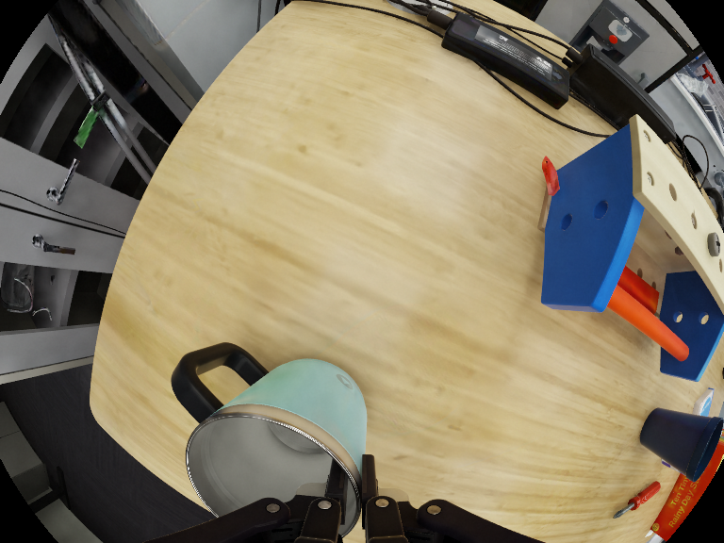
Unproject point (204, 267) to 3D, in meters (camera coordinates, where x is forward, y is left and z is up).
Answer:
(0.215, 0.136, 0.004)

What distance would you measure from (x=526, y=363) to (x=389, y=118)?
25.2cm

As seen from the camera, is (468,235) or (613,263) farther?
(468,235)

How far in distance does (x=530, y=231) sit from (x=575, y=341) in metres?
0.120

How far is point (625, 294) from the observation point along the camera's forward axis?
0.147 metres

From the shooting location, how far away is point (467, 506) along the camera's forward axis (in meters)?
0.201

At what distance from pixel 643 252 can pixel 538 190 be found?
17.3cm

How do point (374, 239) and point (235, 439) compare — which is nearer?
point (235, 439)

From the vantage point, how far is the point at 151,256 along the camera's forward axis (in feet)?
0.707

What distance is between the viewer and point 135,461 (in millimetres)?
934

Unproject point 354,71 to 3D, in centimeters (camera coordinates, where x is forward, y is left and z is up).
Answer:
(23.0, 0.7, 19.9)

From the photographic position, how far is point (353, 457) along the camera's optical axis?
0.107 meters

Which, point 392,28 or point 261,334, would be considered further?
point 392,28

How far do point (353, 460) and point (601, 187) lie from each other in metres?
0.228

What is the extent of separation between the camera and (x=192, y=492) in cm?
19.8

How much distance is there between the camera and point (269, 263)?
0.216m

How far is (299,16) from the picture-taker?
9.34 inches
